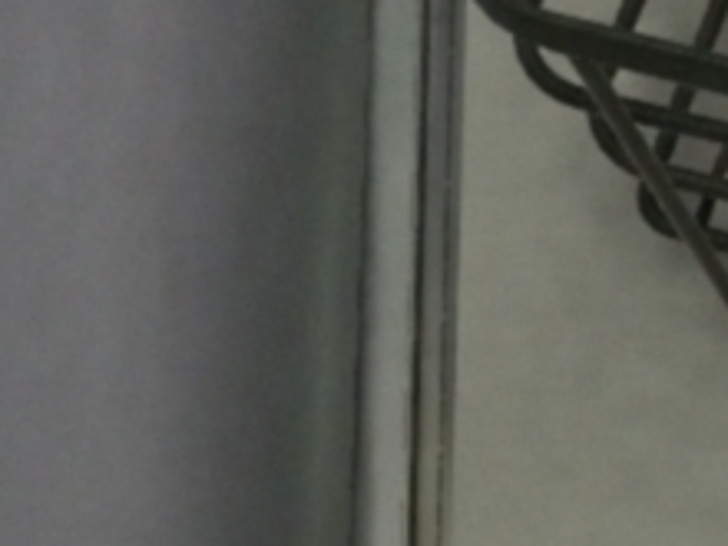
Work out which of point (319, 481) and point (640, 544) is closer to the camera.
A) point (640, 544)
B) point (319, 481)
-> A) point (640, 544)
Looking at this photo, what's the depth of point (395, 306)?
A) 18.5 centimeters
B) 37.5 centimeters
C) 75.9 centimeters
D) 9.2 centimeters
-> C) 75.9 centimeters
Range to point (64, 286)?
A) 29.9 centimeters
B) 64.1 centimeters
C) 13.9 centimeters
D) 137.3 centimeters
-> B) 64.1 centimeters
Find out if point (279, 107) is farther than 200 centimeters from the camera
A) Yes
B) No
-> B) No
How far back is point (282, 190) relative to point (87, 531), as seen by the camera?
A) 7.5 centimeters
B) 11.0 centimeters
C) 16.3 centimeters
D) 24.2 centimeters
-> C) 16.3 centimeters
